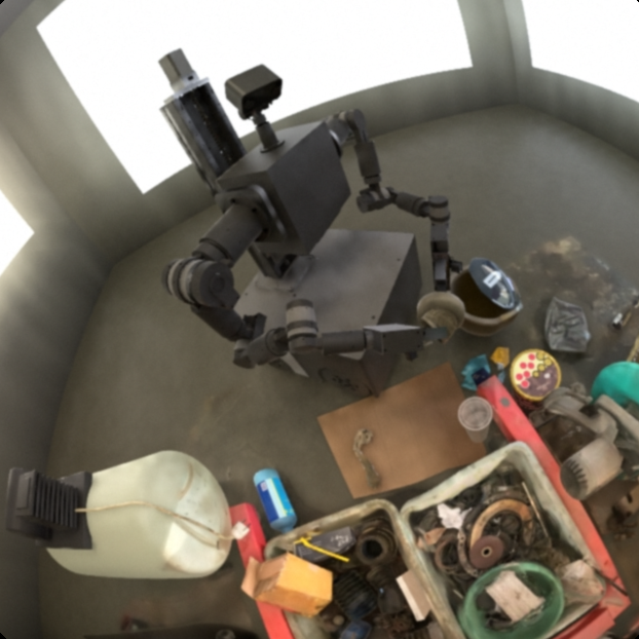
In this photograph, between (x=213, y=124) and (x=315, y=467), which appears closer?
(x=213, y=124)

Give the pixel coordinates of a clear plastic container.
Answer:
(477, 423)

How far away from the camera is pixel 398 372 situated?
1.10 m

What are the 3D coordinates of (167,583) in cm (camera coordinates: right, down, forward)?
(-61.0, 106.0, 81.5)

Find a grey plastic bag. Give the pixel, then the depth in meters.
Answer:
[569,322], 0.907 meters

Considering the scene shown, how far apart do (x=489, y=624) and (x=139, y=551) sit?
2.898ft

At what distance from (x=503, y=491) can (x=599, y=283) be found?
101.3 cm

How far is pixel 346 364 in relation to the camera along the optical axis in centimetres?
88.3

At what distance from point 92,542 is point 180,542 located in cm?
31.0

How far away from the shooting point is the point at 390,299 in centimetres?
93.7

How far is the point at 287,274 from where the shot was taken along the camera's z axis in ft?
3.71

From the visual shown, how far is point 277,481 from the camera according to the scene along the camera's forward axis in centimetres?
94.0

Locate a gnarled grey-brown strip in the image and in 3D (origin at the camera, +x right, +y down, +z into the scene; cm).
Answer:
[366, 462], at (14.7, 45.3, 89.9)

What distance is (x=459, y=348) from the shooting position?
42.02 inches

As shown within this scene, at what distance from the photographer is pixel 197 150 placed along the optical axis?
2.309 feet

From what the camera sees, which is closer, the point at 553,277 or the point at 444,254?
the point at 444,254

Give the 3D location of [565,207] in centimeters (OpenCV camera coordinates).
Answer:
(138.8, -63.4, 127.4)

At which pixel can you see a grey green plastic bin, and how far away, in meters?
(554, 514), 0.513 meters

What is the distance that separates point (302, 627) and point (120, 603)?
39.19 inches

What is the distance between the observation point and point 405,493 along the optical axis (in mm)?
832

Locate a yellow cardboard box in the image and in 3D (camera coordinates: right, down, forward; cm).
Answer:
(306, 585), at (-3.3, 66.9, 57.7)

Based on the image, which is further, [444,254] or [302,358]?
[302,358]
